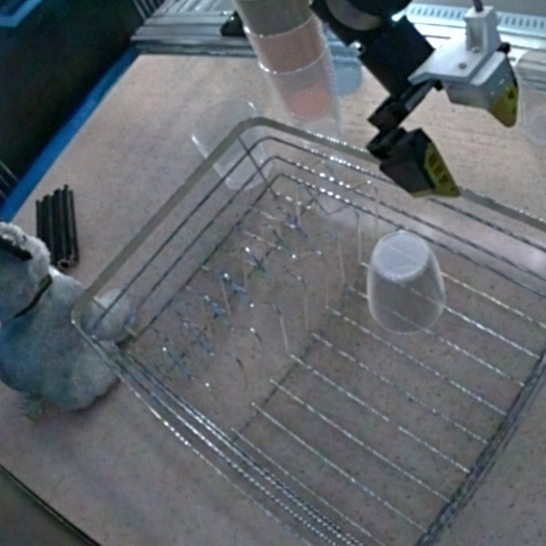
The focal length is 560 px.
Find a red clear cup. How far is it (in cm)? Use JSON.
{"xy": [302, 47], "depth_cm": 56.1}
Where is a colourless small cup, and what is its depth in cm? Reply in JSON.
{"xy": [544, 97], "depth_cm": 51.4}
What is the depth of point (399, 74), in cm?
42.2
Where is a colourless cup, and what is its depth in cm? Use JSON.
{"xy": [397, 264], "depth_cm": 44.6}
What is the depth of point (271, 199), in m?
0.68
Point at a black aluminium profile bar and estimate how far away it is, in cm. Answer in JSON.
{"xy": [48, 218], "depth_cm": 78.6}
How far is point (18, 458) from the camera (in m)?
0.59
